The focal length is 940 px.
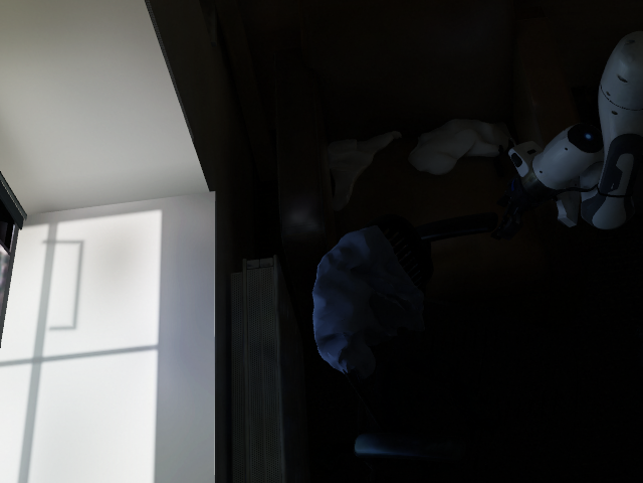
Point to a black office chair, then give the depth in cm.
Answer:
(412, 449), 185.5 cm

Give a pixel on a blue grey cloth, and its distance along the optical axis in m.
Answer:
(355,317), 1.866 m

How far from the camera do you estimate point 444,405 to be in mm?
2123

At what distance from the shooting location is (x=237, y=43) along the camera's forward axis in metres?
2.73

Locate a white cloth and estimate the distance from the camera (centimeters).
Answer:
(354, 153), 267.9 centimeters

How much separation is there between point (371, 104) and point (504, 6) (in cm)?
44.6

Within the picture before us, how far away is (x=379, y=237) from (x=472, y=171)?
72.7cm

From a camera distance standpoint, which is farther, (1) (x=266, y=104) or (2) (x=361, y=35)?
(1) (x=266, y=104)

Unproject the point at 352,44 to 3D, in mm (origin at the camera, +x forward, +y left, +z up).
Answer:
(2548, -83, 534)

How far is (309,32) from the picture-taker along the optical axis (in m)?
2.53

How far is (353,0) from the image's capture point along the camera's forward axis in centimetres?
249.5

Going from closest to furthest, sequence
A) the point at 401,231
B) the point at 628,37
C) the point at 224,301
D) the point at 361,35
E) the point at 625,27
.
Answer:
the point at 628,37 → the point at 401,231 → the point at 224,301 → the point at 361,35 → the point at 625,27

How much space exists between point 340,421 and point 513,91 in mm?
1064

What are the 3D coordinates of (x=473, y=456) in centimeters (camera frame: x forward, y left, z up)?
(212.3, -34.5, -48.6)

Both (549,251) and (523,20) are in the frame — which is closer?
(549,251)

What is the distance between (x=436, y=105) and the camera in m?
2.65

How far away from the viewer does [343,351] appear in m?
1.83

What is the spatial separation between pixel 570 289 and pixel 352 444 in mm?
722

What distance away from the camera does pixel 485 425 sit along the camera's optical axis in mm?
2168

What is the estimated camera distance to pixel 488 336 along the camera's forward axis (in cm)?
229.3
